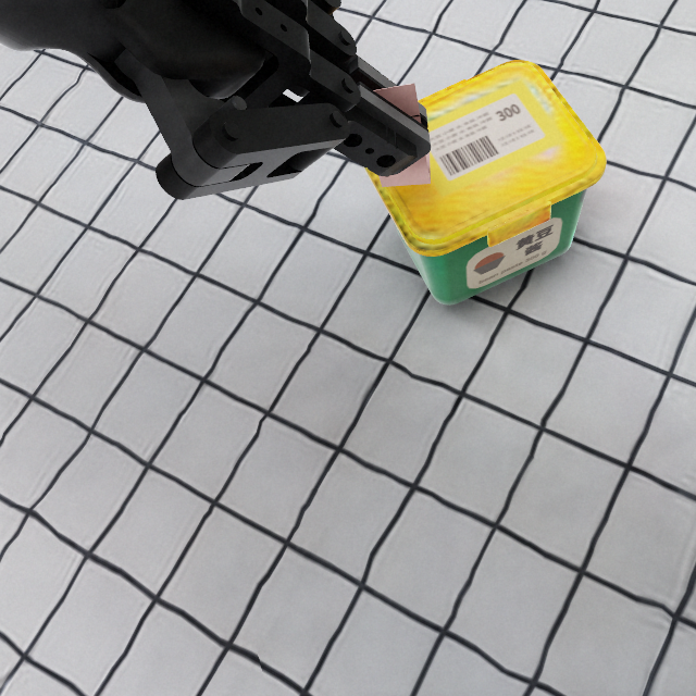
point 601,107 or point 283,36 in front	Point 283,36
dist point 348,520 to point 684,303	7 inches
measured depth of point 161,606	14 inches
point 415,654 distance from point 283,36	9 inches
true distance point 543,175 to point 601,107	5 inches
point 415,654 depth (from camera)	13 inches
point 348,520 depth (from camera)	14 inches
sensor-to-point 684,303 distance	15 inches
